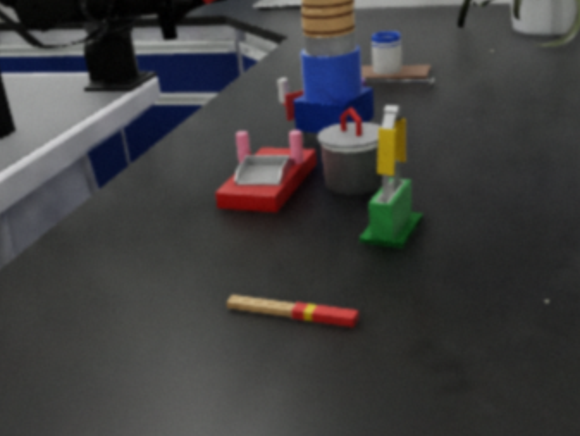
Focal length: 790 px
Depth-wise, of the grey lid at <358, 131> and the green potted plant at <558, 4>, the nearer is the grey lid.
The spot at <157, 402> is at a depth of 0.644 m.
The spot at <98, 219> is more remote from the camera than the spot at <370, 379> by 0.341 m.
